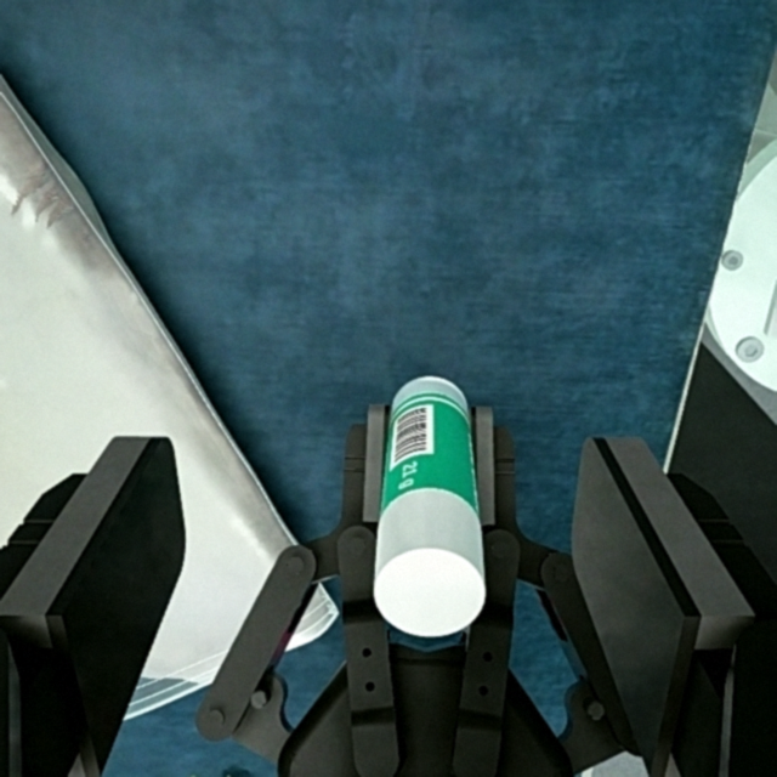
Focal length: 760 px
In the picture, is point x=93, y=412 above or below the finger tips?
Above.
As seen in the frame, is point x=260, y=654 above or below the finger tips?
Below.
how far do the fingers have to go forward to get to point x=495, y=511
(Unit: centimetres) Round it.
11 centimeters.
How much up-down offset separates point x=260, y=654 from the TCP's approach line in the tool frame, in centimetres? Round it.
Down: 10 centimeters.
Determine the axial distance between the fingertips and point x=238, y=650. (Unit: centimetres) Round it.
8 centimeters.
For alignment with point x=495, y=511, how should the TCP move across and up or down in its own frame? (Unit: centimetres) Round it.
Right: 3 centimeters, down: 7 centimeters.
